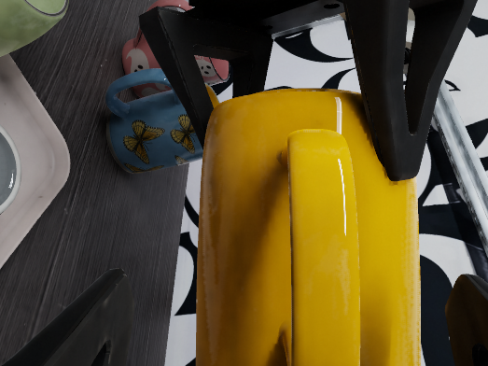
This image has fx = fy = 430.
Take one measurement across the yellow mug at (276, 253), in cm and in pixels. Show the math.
Actual size ≈ 7.4 cm
Opposite edges: (198, 253), (419, 253)
Size in the image = 419 − 198 = 221 px
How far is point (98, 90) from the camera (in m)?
0.49
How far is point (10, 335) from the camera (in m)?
0.32
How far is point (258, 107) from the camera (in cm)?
13.8
